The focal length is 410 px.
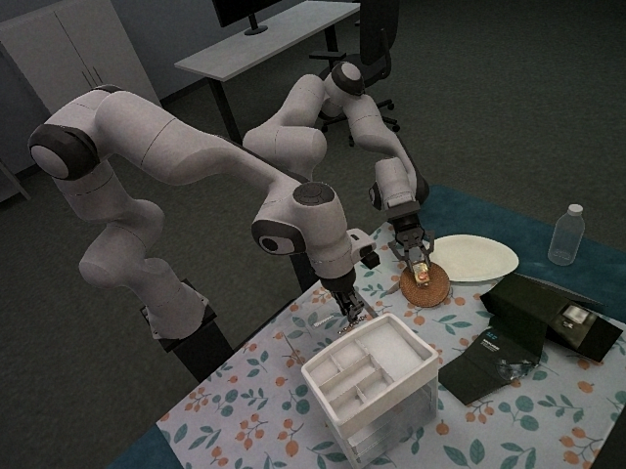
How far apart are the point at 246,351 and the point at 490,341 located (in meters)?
0.62

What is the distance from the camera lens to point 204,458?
923 mm

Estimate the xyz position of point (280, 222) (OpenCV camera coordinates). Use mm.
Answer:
(-58, -22, 718)

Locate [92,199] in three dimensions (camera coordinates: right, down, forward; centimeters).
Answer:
(-45.5, -7.2, 83.6)

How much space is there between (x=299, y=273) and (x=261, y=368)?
51.5 centimetres

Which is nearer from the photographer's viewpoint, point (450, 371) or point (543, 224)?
point (450, 371)

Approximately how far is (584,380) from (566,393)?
2.04 inches

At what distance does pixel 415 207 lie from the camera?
1.08 metres

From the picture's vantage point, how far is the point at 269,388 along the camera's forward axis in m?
1.01

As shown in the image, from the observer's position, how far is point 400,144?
129.9 centimetres

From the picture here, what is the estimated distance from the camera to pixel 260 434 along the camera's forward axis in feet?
3.08

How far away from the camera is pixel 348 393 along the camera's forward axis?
0.74 metres

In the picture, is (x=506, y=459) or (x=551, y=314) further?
(x=551, y=314)

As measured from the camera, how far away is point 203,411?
100.6cm

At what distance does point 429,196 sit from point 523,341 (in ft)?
1.98

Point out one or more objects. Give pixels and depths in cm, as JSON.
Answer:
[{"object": "clear plastic bottle", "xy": [570, 238], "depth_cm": 102.8}, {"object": "dark green cardboard box", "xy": [524, 307], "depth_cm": 93.1}]

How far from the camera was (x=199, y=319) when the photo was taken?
1.19 meters

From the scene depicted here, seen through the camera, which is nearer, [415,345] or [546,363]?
[415,345]
